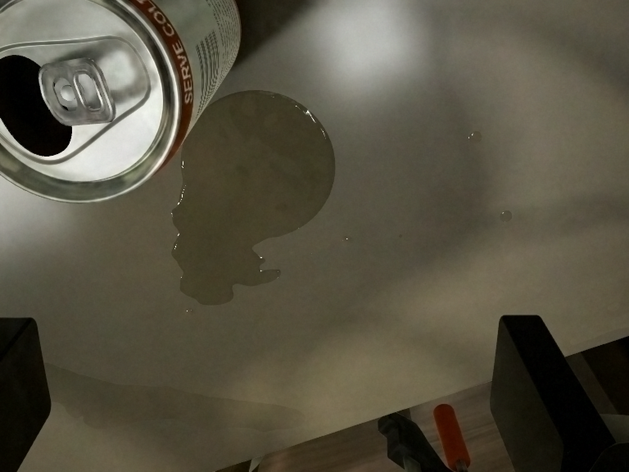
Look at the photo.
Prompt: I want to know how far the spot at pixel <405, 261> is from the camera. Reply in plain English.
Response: From where the picture was taken, the spot at pixel <405, 261> is about 0.327 meters away.

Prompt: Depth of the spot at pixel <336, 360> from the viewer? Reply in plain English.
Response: The distance between the lens and the spot at pixel <336, 360> is 0.349 meters.

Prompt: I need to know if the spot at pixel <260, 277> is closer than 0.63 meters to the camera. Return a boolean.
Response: True

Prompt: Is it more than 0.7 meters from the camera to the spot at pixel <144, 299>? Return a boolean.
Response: False

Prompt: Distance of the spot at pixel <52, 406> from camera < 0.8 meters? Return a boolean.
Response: True

